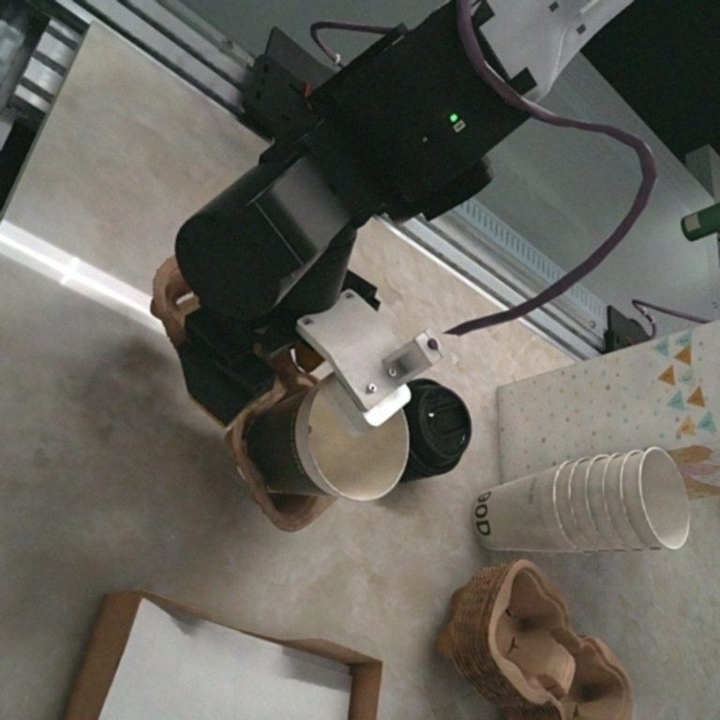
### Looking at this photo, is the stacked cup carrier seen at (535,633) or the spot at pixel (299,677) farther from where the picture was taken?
the stacked cup carrier seen at (535,633)

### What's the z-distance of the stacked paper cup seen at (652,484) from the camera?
0.701m

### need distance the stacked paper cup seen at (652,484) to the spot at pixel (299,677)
0.366m

